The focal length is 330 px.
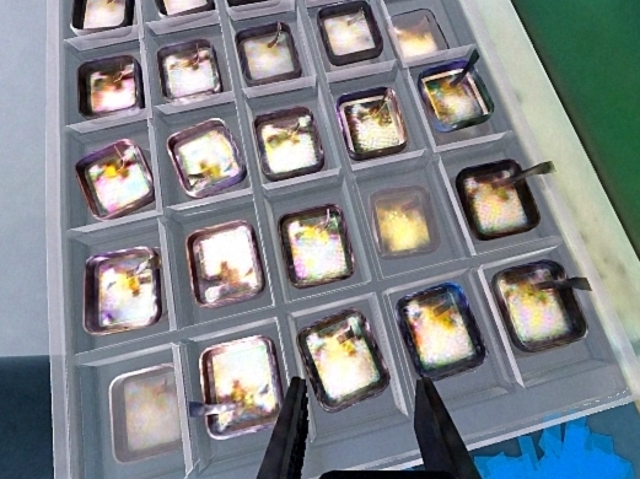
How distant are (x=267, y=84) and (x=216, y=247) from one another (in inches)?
4.57

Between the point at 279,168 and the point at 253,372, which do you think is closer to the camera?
the point at 253,372

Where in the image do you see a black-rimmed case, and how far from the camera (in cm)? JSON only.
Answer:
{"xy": [487, 213], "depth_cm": 19.3}

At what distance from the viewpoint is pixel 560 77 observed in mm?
238

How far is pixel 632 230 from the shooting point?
200 mm

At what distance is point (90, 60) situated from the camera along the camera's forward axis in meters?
0.243

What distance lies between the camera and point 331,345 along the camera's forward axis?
0.178 m

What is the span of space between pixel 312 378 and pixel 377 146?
14.4 centimetres

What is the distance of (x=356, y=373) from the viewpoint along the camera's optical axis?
17.3cm

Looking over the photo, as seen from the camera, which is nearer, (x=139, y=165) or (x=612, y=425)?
(x=612, y=425)

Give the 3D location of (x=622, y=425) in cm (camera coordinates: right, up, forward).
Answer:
(16.6, -10.3, 16.6)

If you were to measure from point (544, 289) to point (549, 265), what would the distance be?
0.016 m

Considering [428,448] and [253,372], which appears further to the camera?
[253,372]

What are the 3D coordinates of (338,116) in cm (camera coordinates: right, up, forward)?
(1.2, 7.8, 21.6)

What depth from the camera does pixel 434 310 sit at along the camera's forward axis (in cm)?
17.8

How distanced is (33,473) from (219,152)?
43.7 cm

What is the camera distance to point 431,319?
6.98 inches

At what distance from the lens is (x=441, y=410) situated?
118 millimetres
